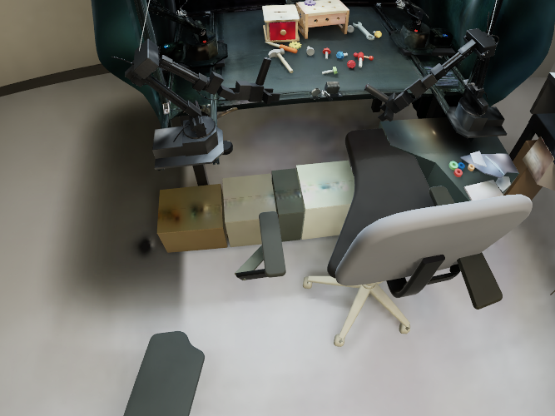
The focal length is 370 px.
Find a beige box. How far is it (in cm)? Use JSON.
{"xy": [237, 195], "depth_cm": 168.6}
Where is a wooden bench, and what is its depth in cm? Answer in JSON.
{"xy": [305, 14], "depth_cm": 144.4}
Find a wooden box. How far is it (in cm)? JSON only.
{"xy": [276, 30], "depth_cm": 148.3}
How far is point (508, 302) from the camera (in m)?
1.48
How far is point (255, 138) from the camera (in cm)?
223.2
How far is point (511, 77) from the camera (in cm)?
110.5
